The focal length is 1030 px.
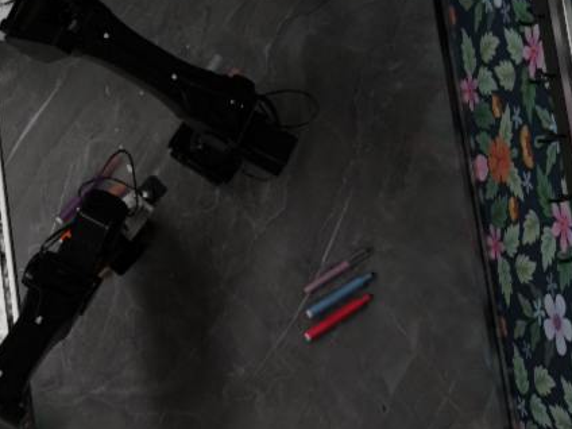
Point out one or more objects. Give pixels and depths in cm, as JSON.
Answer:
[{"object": "blue pen", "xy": [313, 310], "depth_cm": 157.5}]

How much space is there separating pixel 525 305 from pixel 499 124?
0.27 m

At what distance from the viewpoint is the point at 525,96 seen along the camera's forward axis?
1474mm

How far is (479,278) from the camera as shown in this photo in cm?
164.6

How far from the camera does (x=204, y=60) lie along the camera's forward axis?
1617 millimetres

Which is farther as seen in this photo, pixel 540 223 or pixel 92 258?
pixel 540 223

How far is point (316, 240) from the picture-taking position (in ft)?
5.27

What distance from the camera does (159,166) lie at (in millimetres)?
1586

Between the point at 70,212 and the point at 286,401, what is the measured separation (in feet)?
1.43

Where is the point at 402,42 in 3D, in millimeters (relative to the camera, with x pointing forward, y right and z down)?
(1665, 186, -275)

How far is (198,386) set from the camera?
155.2 cm

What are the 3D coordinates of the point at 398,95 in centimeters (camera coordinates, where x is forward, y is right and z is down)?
(165.3, 17.9, -19.0)

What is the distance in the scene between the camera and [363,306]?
63.09 inches

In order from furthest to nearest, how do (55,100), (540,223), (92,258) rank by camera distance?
(55,100), (540,223), (92,258)

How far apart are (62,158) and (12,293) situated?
0.718ft

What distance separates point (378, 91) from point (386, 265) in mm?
277

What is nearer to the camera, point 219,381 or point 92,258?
point 92,258

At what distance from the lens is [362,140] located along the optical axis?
5.365 ft
